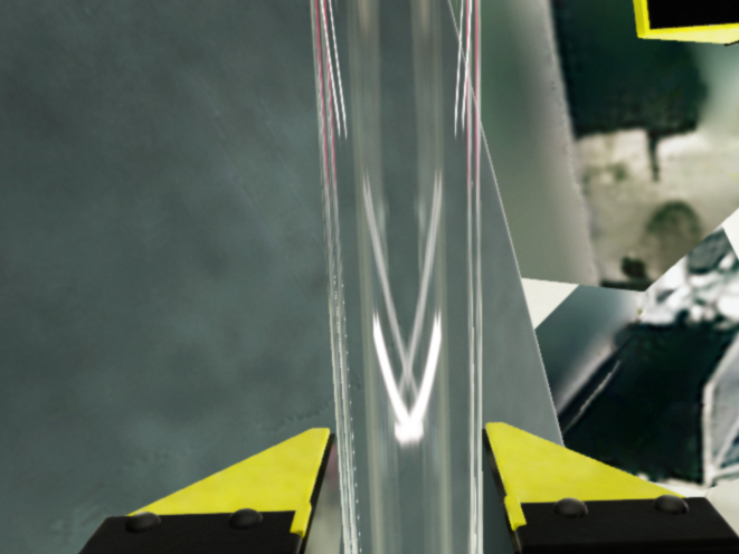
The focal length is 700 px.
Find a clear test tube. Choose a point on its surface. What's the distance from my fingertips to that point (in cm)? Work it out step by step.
Where the fingertips would meet: at (409, 492), depth ~ 11.4 cm
Clear test tube: at (403, 53), depth ~ 7.8 cm
Ahead = object depth - fingertip depth = 7.8 - 11.4 = -3.6 cm
Right of the fingertips ~ 0.0 cm
Down from the fingertips ~ -5.5 cm
Total distance = sqrt(ahead**2 + right**2 + down**2) = sqrt((-3.6)**2 + 0.0**2 + (-5.5)**2) = 6.6 cm
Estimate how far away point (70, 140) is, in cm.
24.9
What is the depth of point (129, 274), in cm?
27.0
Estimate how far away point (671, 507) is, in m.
0.076
